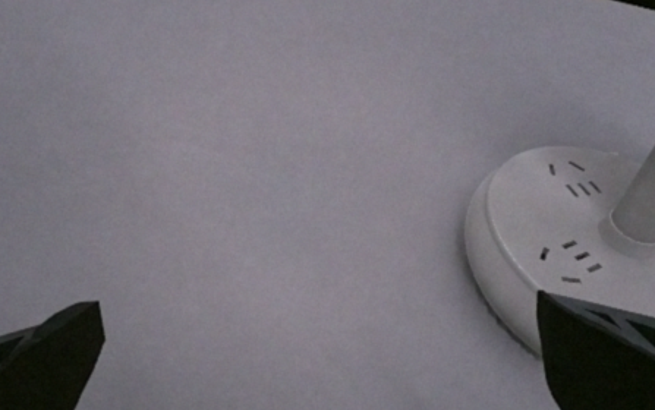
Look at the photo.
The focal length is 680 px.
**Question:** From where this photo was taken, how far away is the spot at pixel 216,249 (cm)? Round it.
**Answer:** roughly 27 centimeters

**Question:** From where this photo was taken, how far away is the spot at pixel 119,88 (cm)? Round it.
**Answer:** roughly 33 centimeters

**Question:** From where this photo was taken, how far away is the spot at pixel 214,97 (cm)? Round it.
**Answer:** roughly 34 centimeters

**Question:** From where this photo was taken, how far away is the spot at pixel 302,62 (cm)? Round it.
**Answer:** roughly 38 centimeters

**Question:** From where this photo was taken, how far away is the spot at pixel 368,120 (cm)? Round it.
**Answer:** roughly 35 centimeters

